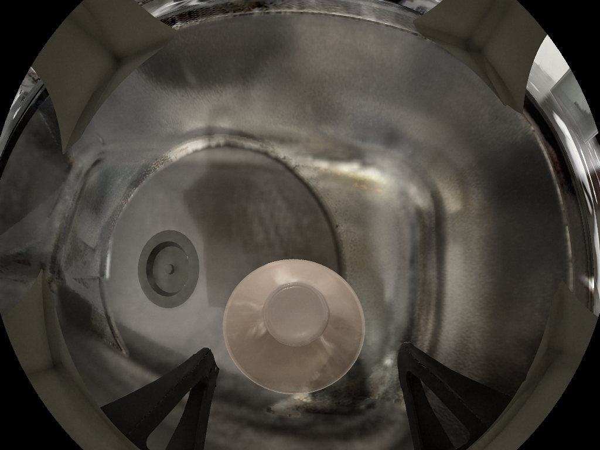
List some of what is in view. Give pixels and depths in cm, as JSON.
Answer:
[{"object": "translucent round container", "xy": [314, 337], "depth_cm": 16.4}]

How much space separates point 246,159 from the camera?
8.81 inches

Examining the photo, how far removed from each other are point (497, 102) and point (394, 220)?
0.150 meters

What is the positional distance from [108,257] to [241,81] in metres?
0.257

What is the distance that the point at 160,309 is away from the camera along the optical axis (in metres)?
0.181

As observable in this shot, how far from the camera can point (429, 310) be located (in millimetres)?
164

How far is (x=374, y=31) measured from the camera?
0.316 feet

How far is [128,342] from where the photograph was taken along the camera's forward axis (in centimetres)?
16.6

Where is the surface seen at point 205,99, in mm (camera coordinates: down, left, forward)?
(-122, 91, 170)

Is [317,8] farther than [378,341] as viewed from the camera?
No

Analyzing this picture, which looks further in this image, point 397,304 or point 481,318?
point 397,304

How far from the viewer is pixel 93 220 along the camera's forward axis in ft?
0.684

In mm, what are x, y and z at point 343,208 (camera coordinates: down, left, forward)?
(-16, -43, 211)

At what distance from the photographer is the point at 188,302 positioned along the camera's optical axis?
0.185 meters

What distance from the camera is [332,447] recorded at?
4.95 inches

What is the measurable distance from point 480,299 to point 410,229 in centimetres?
10.3

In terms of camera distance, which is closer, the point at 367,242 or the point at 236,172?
the point at 367,242

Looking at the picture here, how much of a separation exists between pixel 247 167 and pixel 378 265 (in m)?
0.168
